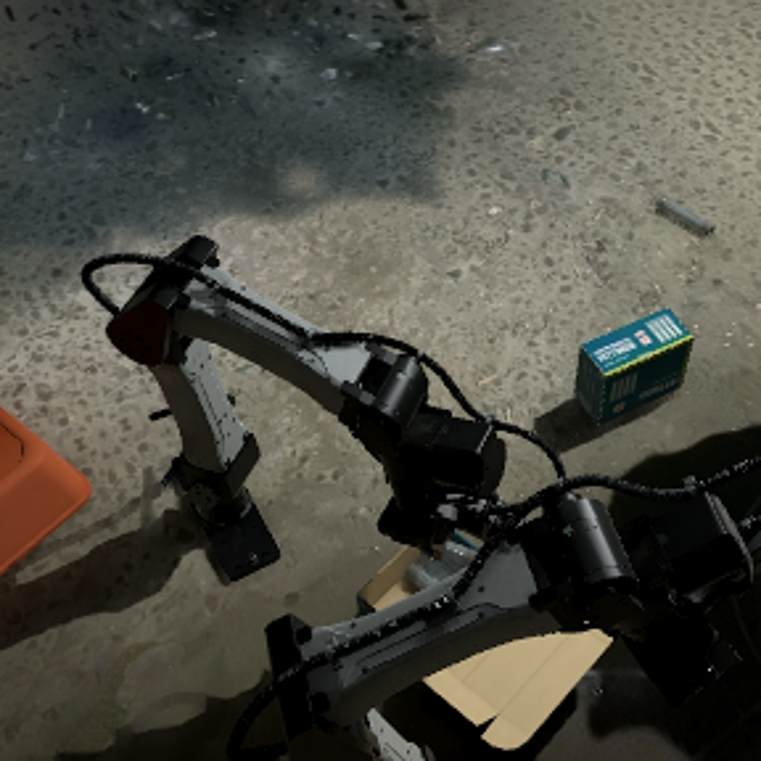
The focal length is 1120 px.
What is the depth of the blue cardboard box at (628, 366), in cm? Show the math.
True size ≈ 17.9 cm
Edges: (573, 392), (694, 336)
Size in the image = √((694 − 573)² + (392 − 336)²) = 133 px
Depth = focal length × true size / size in the image = 1120 × 17.9 / 133 = 150.7 cm
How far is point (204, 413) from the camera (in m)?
1.203
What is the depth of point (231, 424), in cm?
125.7
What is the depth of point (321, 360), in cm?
104.6
